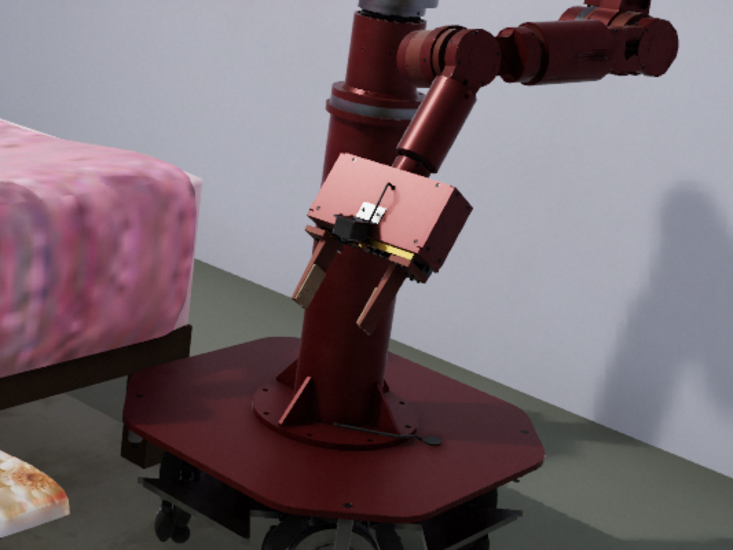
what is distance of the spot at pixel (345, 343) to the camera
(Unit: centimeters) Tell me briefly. It's 198 centimeters away.
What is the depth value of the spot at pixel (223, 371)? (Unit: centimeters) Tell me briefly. It's roughly 218 centimeters from the lens.
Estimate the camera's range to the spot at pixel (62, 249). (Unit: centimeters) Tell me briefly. It's about 199 centimeters away.
